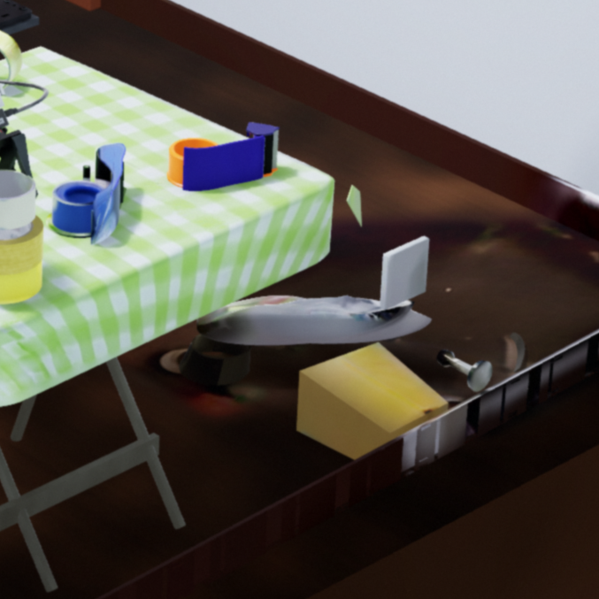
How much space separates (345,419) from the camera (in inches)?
193.39

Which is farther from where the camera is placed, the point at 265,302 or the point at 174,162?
the point at 265,302

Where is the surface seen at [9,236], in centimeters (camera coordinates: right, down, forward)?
(-37.4, -8.1, 423.2)

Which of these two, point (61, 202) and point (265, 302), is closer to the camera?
point (61, 202)

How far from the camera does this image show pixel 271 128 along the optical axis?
4512 mm

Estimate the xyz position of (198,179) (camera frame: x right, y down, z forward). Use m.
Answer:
(-0.137, -0.164, 4.471)

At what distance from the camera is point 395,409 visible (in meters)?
4.905

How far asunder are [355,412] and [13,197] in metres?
0.936

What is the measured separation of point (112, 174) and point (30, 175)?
0.210 metres

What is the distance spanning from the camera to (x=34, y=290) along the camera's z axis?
4198 mm

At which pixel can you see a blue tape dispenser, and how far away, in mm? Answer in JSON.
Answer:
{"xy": [81, 210], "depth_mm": 4335}

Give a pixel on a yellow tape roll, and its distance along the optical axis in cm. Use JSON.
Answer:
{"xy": [32, 285], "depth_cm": 419.1}

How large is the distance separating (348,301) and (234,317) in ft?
0.588

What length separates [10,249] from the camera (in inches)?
163.01

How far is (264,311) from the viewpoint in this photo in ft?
16.472

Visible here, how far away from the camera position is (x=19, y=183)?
4.190 metres

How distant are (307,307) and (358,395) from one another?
0.627 ft

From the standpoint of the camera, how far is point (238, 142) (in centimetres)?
447.4

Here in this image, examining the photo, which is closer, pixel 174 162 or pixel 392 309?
pixel 174 162
